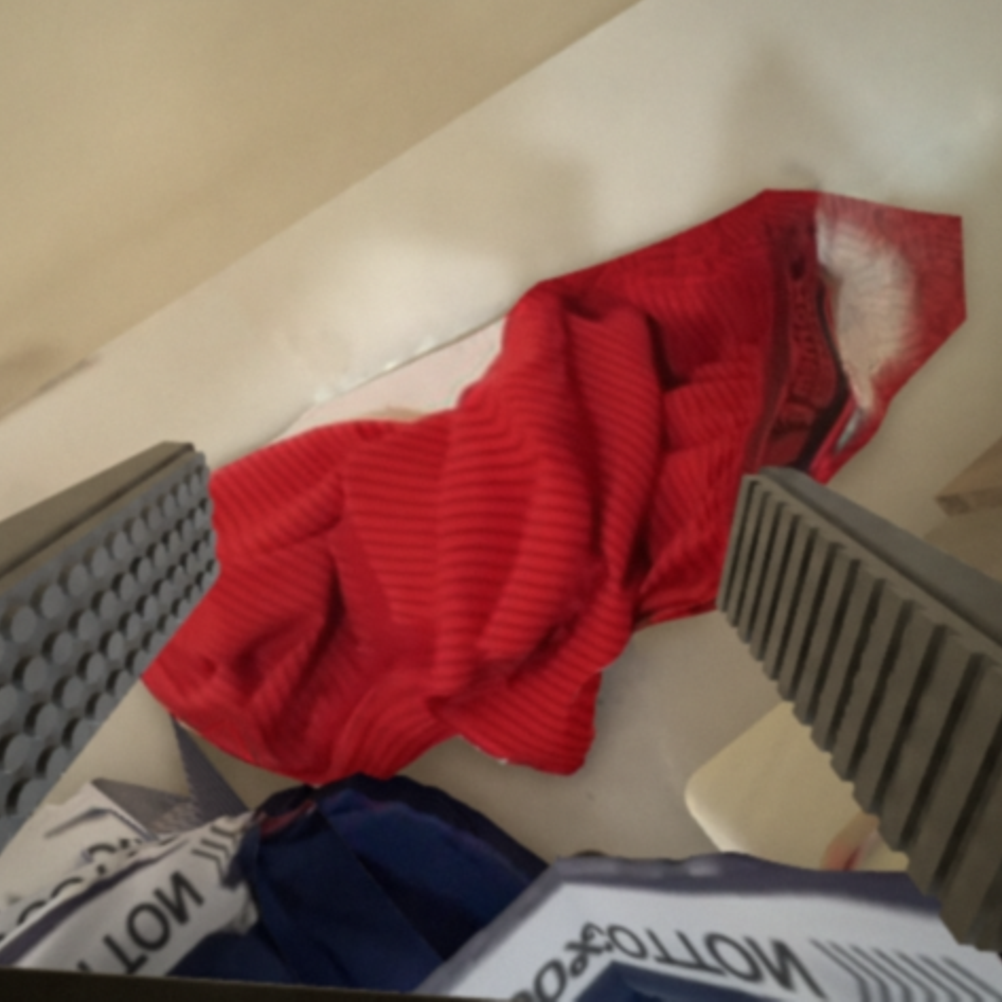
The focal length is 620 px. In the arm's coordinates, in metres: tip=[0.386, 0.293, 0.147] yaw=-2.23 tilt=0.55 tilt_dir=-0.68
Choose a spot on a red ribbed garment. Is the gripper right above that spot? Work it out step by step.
Red ribbed garment: at (361, 564)
Where the gripper would land: (459, 556)
Error right in the picture: about -0.033 m
Error up in the picture: about -0.004 m
Picture right, in the arm's axes = (cos(yaw), sin(yaw)) = (cos(-2.23), sin(-2.23)) = (-0.612, -0.790)
Picture up, in the arm's axes = (-sin(yaw), cos(yaw)) = (0.790, -0.612)
Move = error right * picture right + error up * picture up = -0.033 * (-0.612, -0.790) + (-0.004) * (0.790, -0.612) = (0.017, 0.029) m
Target = tip + move = (0.386, 0.293) + (0.017, 0.029) = (0.403, 0.322) m
Distance to move = sqrt(0.017^2 + 0.029^2) = 0.034 m
Lined up (within 0.02 m)? 0.034 >= 0.02, so no
